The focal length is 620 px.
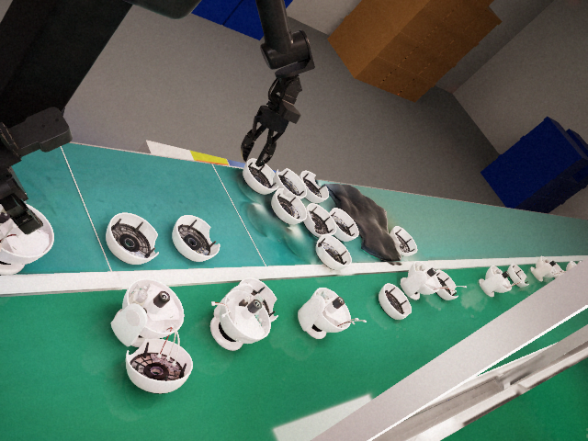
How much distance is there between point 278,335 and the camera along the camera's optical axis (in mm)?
1455

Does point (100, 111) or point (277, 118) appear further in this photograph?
point (100, 111)

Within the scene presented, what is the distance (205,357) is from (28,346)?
0.360 metres

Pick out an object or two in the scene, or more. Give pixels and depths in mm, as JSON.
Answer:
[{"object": "black cloth", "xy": [369, 229], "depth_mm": 2095}, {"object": "white cover", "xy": [260, 184], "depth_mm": 1764}]

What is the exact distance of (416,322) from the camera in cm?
195.8

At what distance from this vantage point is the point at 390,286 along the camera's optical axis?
1.926 meters

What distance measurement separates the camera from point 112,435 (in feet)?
3.299

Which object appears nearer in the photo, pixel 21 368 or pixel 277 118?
pixel 21 368

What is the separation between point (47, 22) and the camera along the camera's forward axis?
124.0cm

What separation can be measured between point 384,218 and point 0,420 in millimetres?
1563

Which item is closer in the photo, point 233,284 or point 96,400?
point 96,400

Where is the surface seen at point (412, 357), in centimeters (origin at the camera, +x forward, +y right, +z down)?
(180.2, 34.6, 40.2)

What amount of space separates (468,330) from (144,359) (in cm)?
138.3

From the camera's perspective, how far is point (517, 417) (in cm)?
203.1

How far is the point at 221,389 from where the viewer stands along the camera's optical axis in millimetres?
1229

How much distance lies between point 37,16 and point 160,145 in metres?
0.813

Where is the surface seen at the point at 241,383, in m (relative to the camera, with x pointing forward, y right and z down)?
(1.274, -0.109, 0.337)

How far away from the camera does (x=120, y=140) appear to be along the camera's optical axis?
2796 millimetres
